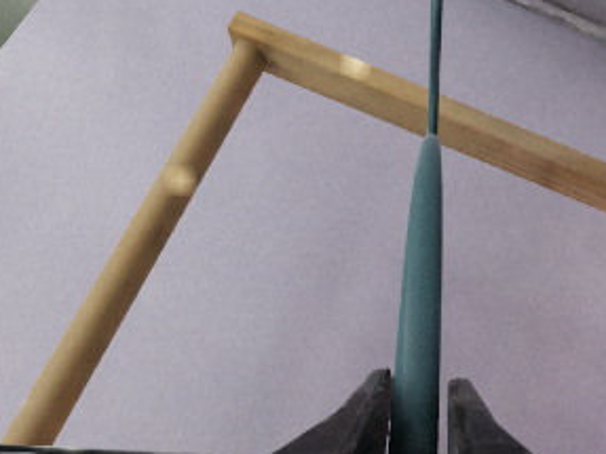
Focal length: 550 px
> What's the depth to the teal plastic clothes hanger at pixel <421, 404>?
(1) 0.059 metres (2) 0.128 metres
(2) 0.128 metres
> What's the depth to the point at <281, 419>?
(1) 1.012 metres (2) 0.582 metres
(2) 0.582 metres
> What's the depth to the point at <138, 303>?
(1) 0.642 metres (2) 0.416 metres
(1) 0.642 metres
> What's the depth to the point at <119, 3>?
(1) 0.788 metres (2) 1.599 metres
(1) 0.788 metres
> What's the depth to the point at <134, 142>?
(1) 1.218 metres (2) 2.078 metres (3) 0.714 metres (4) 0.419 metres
(3) 0.714 metres
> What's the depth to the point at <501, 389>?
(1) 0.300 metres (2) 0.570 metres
(2) 0.570 metres
